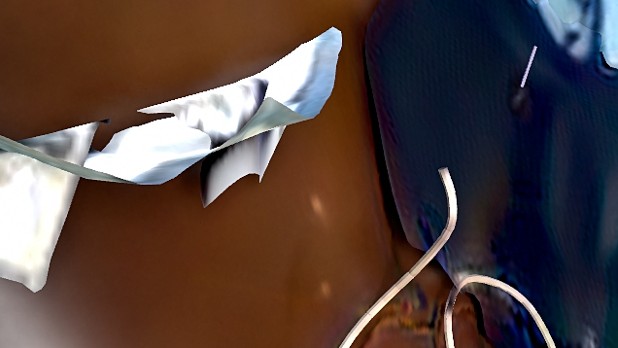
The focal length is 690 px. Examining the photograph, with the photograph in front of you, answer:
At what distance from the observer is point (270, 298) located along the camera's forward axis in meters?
0.354

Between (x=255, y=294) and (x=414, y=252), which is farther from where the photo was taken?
(x=414, y=252)

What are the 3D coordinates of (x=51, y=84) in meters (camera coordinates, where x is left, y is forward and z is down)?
(0.103, 0.271, -0.036)

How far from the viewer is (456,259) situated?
0.441 metres

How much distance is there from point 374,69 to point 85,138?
0.201 metres

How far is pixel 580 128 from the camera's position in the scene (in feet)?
1.654

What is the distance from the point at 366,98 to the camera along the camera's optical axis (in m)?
0.402

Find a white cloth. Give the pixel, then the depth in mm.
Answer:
(4, 216), 228 mm

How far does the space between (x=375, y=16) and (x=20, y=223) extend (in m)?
0.243

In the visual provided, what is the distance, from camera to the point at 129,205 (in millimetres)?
297

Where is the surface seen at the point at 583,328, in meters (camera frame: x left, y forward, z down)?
(-0.209, 0.534, 0.117)

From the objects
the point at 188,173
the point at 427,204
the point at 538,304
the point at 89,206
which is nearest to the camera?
the point at 89,206

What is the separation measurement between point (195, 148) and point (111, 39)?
58 mm

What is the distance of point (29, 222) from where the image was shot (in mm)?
234

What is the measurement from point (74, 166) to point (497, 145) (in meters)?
0.319

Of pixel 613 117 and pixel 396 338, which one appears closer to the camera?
pixel 396 338

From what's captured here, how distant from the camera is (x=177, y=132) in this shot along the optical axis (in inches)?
11.77

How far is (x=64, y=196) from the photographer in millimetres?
241
